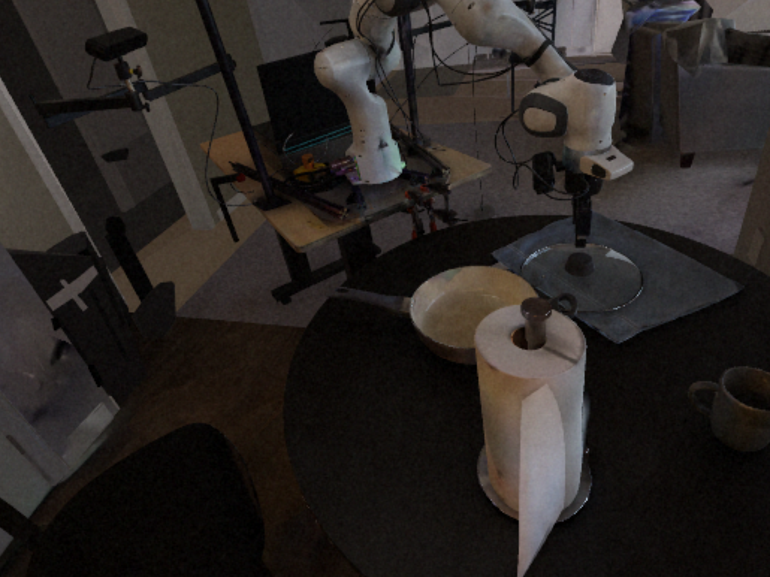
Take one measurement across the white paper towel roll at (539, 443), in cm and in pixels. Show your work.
True size ≈ 12.6 cm
Edges: (486, 449), (581, 439)
Size in the image = √((581 - 486)² + (449 - 439)²) = 96 px
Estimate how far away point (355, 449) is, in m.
0.832
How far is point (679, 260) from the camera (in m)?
1.123
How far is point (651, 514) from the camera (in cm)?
68.0
